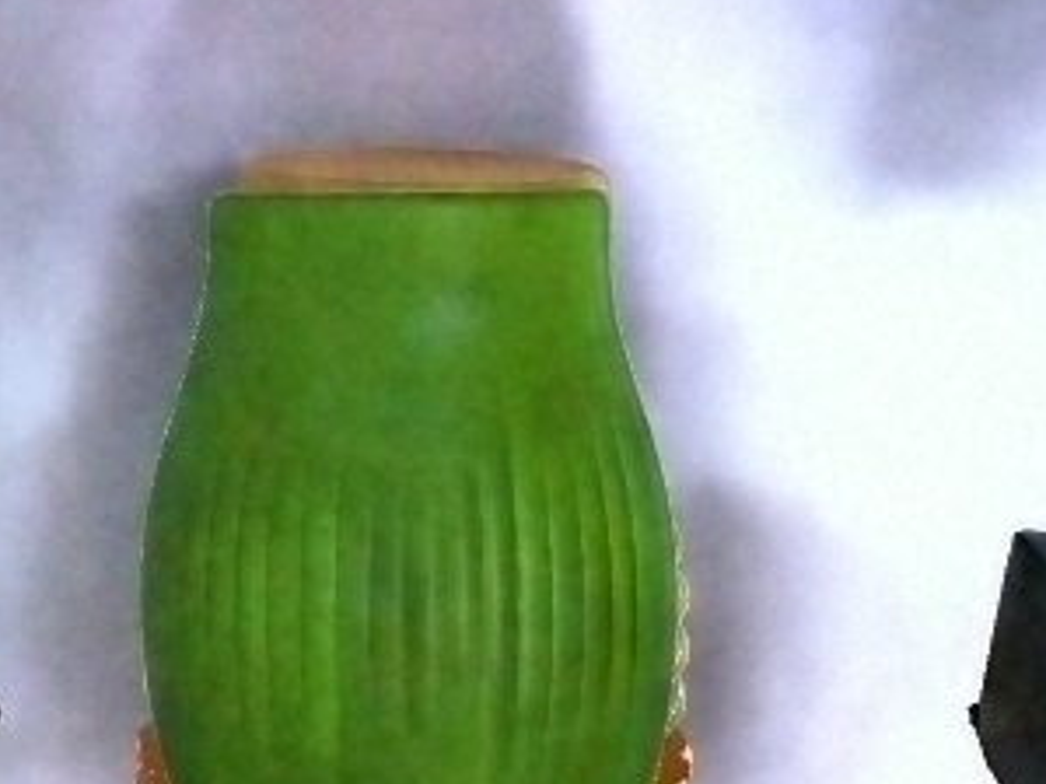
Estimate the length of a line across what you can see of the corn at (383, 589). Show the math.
True size ≈ 3.5 cm
Endpoints: (139, 589), (677, 589)
Size in pixels = 677 - 139 = 538 px
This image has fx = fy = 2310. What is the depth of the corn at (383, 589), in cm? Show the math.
Depth = focal length · true size / size in pixels = 2310 · 3.5 / 538 = 15.0 cm
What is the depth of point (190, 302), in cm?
17.8
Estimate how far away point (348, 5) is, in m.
0.172
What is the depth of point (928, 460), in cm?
18.1
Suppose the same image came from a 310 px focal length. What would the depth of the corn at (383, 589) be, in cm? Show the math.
Depth = focal length · true size / size in pixels = 310 · 3.5 / 538 = 2.0 cm
